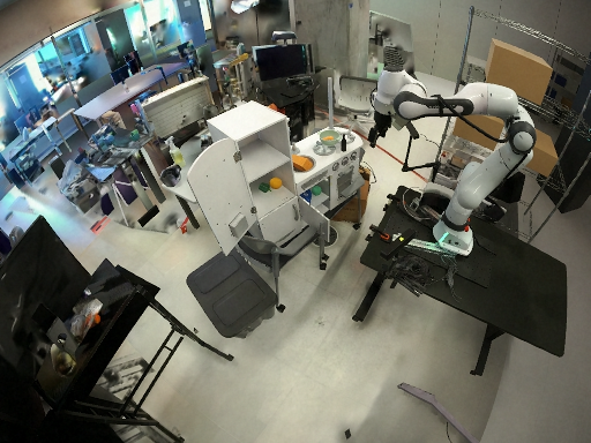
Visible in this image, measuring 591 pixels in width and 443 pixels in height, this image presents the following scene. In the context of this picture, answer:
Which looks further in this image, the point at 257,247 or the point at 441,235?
the point at 257,247

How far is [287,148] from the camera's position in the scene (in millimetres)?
1203

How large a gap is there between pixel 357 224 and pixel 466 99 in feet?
5.414

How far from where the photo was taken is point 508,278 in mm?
1040

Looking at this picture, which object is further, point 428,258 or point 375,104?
point 428,258

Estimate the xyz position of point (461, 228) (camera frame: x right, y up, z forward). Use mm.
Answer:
(735, -33, 1035)

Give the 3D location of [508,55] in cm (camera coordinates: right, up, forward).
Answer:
(142.0, 110.5, 114.3)

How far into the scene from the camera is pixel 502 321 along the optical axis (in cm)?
91.2

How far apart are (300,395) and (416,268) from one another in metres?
1.055

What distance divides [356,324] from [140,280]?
1.373 meters

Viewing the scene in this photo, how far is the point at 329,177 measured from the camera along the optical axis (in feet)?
4.975

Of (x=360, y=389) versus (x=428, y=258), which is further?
(x=360, y=389)

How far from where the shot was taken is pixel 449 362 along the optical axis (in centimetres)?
144.0

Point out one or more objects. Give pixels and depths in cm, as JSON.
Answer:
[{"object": "fridge door", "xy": [222, 179], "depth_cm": 101.0}]

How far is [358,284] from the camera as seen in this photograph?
191.4 centimetres

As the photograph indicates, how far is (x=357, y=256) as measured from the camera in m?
2.070

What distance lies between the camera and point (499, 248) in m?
1.157

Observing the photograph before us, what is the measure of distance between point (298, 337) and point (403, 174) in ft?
6.430
